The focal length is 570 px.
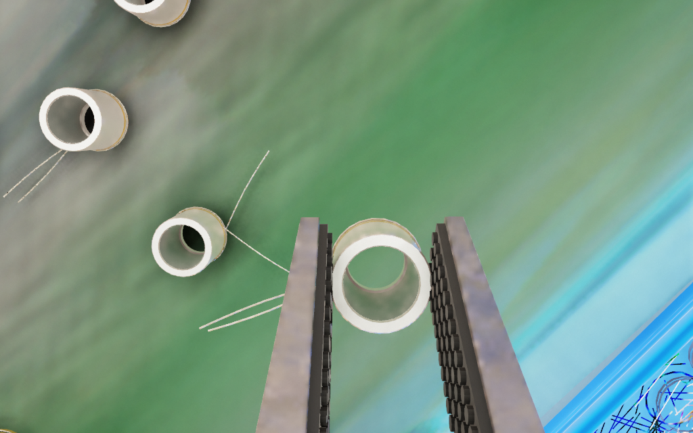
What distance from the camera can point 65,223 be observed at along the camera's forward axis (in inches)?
10.29

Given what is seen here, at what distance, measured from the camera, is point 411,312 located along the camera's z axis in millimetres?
138

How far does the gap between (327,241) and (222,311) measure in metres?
0.152

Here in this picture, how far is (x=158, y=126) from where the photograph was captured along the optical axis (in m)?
0.255

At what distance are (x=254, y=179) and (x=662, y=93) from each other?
187mm

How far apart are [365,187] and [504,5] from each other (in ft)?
0.327

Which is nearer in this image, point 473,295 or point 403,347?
point 473,295

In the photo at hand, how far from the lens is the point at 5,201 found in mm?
260

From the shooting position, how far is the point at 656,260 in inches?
10.42

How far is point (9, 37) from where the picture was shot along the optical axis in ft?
0.815

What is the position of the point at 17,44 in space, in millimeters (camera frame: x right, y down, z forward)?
(-144, -75, 249)

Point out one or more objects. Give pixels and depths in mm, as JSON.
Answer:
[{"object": "hollow cylinder", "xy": [387, 310], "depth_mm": 147}]

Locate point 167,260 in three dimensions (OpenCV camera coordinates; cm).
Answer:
(-7.4, 1.8, 23.4)

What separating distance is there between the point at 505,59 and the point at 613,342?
14.3 cm

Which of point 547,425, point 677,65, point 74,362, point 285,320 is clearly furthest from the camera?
point 74,362

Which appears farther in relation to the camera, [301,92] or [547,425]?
[301,92]

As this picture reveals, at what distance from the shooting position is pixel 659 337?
21.9 centimetres

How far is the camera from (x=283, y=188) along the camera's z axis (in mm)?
259
